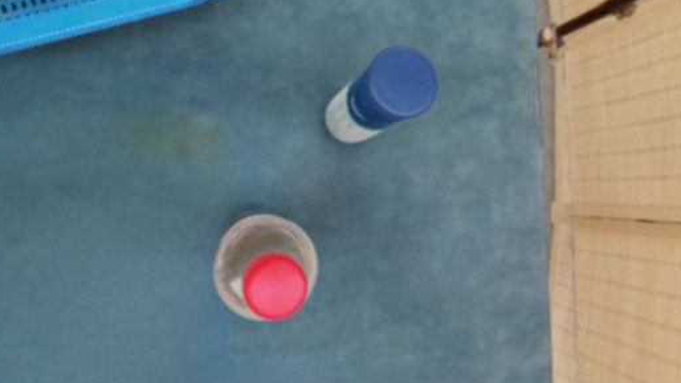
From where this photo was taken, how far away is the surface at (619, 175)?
The surface at (619, 175) is at a depth of 116 cm.

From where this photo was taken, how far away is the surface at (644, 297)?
The surface at (644, 297) is at a depth of 106 cm.

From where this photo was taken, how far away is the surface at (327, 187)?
The surface at (327, 187) is at a depth of 50 cm.

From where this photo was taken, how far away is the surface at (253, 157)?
The surface at (253, 157) is at a depth of 48 cm.

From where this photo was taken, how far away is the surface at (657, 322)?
The surface at (657, 322) is at a depth of 102 cm.

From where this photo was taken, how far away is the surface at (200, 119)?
The surface at (200, 119) is at a depth of 47 cm.

